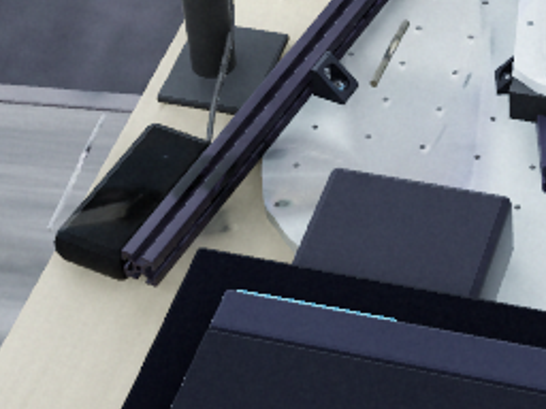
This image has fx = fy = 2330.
At what distance from the camera does the spot at (203,154) appear?
(a) 2 ft
(b) 5 ft
=> b
At what distance from the camera does the spot at (84,237) appear?
(a) 8 ft
(b) 5 ft
(c) 4 ft
(d) 2 ft
=> b
At what distance from the camera does the spot at (161,92) appear?
(a) 2 ft
(b) 6 ft
(c) 3 ft
=> b
At what distance from the camera does the spot at (495,67) appear?
(a) 3 ft
(b) 2 ft
(c) 4 ft
(d) 6 ft
=> d
At what distance from the camera does the spot at (107,175) appear?
(a) 2 ft
(b) 5 ft
=> b
At what distance from the camera does the spot at (54,341) appear?
(a) 5 ft
(b) 2 ft
=> a
Guess how far the spot at (41,361) is from the lens.
(a) 9 ft
(b) 5 ft
(c) 3 ft
(d) 2 ft
=> b
